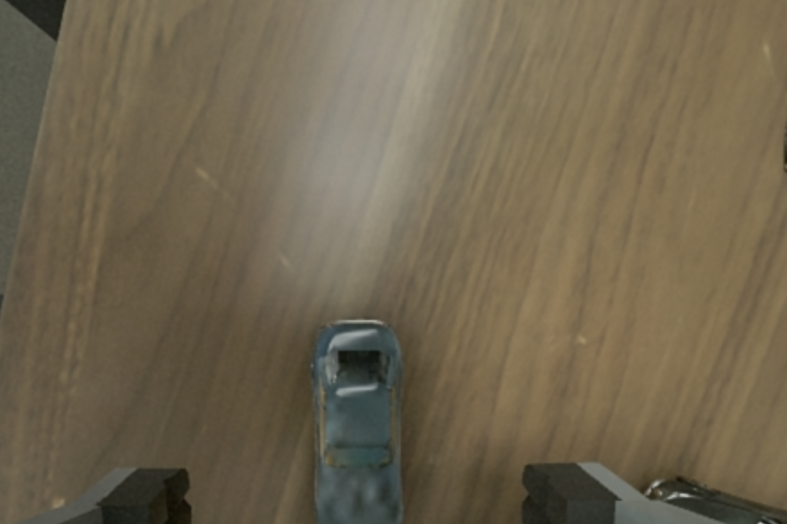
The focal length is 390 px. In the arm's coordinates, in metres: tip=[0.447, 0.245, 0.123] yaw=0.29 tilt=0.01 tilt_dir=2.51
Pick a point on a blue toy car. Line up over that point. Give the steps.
Blue toy car: pixel (372, 406)
Where the gripper would land: (354, 447)
Offset right in the image ≈ 0.006 m
Offset up in the image ≈ 0.012 m
Image right, in the arm's axes = (cos(yaw), sin(yaw)) = (cos(0.29), sin(0.29)) = (0.958, 0.286)
Image up, in the arm's axes = (-sin(yaw), cos(yaw)) = (-0.286, 0.958)
Move = offset right · image right + offset up · image up = 0.006 · (0.958, 0.286) + 0.012 · (-0.286, 0.958) = (0.002, 0.013) m
Goal = tip + move = (0.447, 0.245) + (0.002, 0.013) = (0.449, 0.258) m
Length of the move = √(0.002² + 0.013²) = 0.013 m
Already lined up (within 0.02 m)? 0.013 < 0.02, so yes
